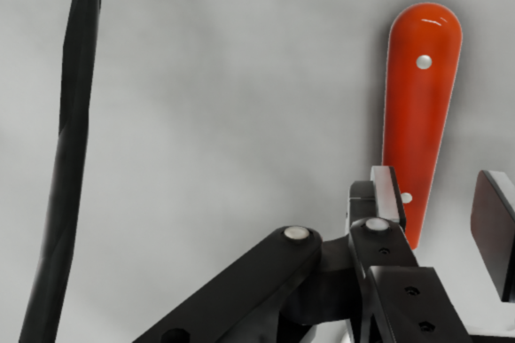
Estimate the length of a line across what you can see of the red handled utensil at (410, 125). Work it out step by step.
True size ≈ 1.9 cm
Edge pixels: (383, 121), (443, 131)
Apparent size = √((443 - 383)² + (131 - 121)²) = 61 px
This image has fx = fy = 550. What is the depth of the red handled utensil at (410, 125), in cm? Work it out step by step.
Depth = focal length · true size / apparent size = 550 · 1.9 / 61 = 17.1 cm
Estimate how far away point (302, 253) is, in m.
0.114
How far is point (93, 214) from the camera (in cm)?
21.7
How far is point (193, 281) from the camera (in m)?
0.234
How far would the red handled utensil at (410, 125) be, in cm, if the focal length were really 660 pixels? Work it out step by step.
Depth = focal length · true size / apparent size = 660 · 1.9 / 61 = 20.6 cm
